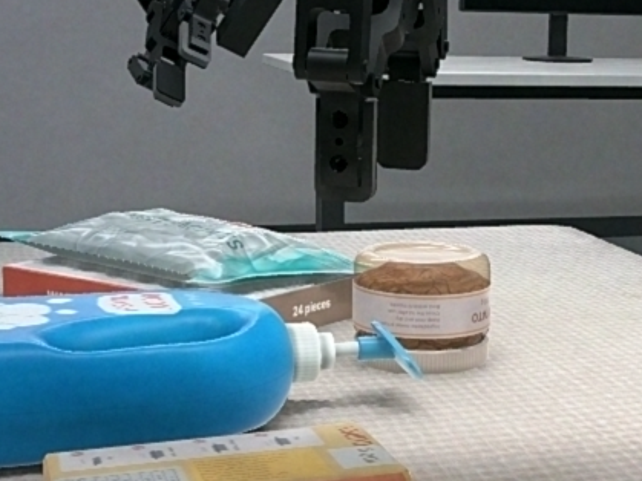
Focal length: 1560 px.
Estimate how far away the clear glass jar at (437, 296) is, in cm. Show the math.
True span ≈ 8.2 cm
Endpoints: (352, 296), (490, 296)
Span in the image = 490 − 352 = 138 px
Depth = focal length × true span / span in the image = 1560 × 8.2 / 138 = 92.7 cm
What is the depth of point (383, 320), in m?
0.913
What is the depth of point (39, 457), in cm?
72.0
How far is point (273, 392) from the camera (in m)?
0.779
